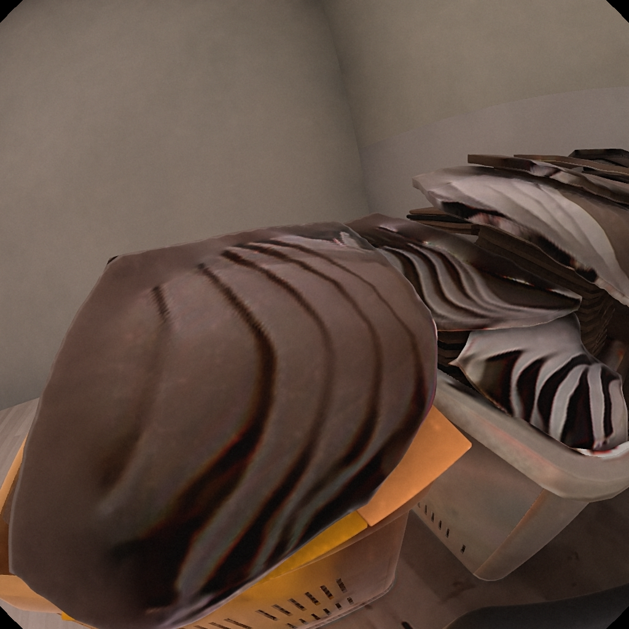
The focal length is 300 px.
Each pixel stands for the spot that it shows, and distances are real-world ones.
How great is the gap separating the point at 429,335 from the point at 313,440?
100 mm

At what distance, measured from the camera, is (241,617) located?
0.624 feet

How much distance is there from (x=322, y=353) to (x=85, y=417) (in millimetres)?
96

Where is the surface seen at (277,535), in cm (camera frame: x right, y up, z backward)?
(-1.4, -8.4, -9.0)

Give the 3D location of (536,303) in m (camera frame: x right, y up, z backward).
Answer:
(0.190, 0.009, -0.204)

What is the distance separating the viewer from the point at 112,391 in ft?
0.278

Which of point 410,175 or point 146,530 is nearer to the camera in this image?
point 146,530

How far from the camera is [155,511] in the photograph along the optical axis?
71 mm

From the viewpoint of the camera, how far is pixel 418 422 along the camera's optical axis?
0.126 meters

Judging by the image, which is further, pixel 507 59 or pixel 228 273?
pixel 507 59

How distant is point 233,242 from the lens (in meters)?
0.184

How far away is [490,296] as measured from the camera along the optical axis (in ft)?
0.746

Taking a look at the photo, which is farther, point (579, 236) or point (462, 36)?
point (462, 36)

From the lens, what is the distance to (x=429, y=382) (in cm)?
13.8

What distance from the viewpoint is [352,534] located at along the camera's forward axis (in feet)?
0.433

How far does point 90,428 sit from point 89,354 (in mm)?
32

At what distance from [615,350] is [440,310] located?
0.313m
